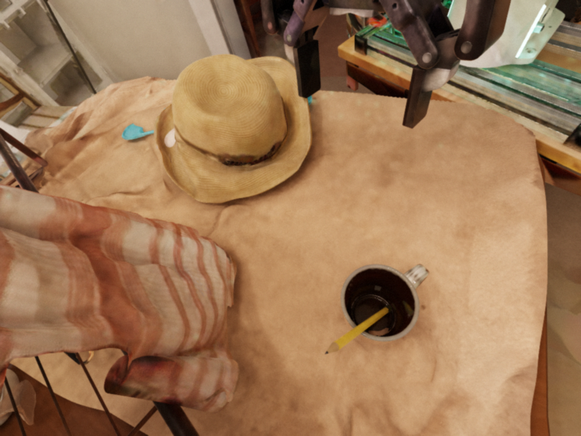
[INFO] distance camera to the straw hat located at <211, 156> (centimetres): 48.5
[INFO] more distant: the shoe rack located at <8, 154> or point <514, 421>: shoe rack located at <8, 154>
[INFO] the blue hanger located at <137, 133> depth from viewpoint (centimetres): 60.2
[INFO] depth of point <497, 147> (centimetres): 43.8
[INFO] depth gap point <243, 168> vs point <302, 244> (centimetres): 7.8
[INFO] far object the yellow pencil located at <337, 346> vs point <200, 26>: point <200, 26>
